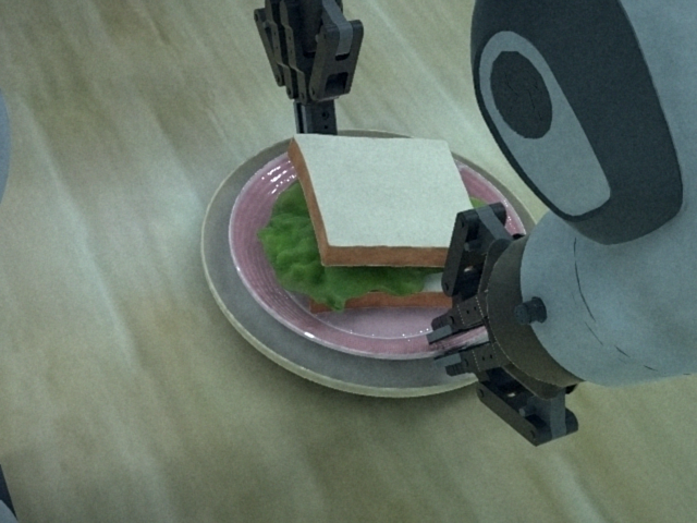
Comparing how far the spot at (503, 238) and the spot at (190, 257) are from the camera, the nearer is the spot at (503, 238).
The spot at (595, 56) appears at a camera distance of 351 millimetres.
From the lens, the spot at (149, 133) is about 779 millimetres away.
From the viewpoint of this photo, the spot at (253, 488) is 598 millimetres away.
